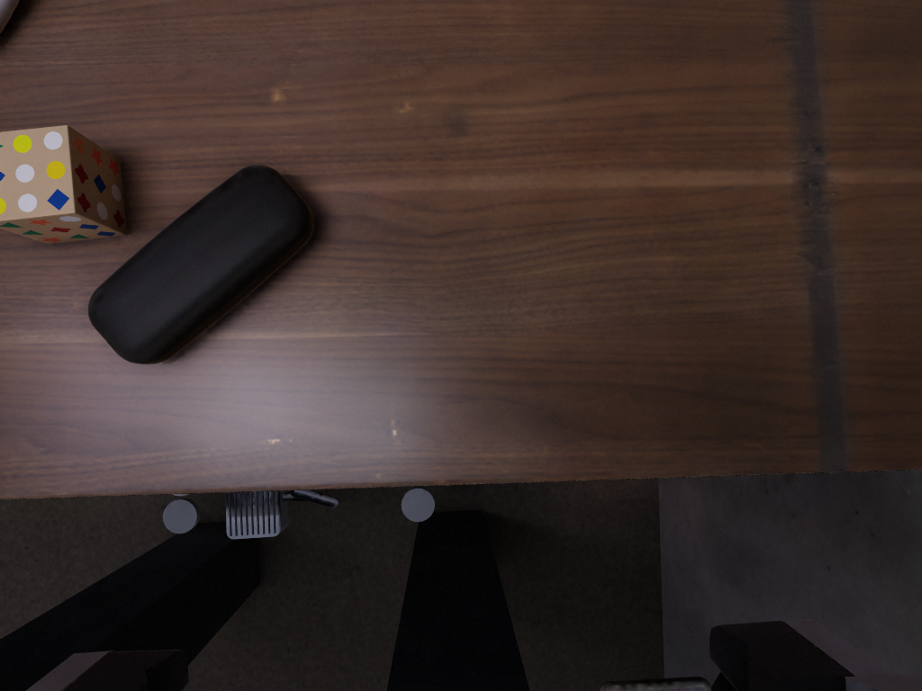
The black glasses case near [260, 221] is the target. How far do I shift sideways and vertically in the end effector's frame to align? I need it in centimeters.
Left by 12.3 cm, then up by 13.9 cm
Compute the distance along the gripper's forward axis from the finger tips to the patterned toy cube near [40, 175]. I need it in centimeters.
Roughly 26.0 cm
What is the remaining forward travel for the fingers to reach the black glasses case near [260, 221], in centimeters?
Roughly 27.7 cm
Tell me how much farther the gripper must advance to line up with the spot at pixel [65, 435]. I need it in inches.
Roughly 12.3 in
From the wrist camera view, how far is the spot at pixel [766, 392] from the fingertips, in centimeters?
Roughly 39.1 cm
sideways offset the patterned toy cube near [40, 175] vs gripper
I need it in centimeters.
Left by 25.2 cm
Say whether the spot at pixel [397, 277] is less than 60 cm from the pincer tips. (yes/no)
Yes
